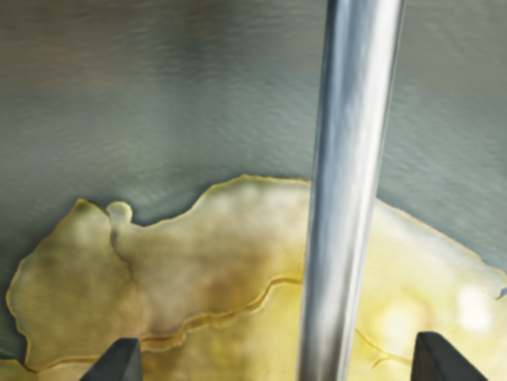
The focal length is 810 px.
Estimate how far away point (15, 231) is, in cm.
17.8
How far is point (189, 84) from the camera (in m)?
0.157
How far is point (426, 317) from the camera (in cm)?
19.2
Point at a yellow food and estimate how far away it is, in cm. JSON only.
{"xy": [88, 294], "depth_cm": 19.0}
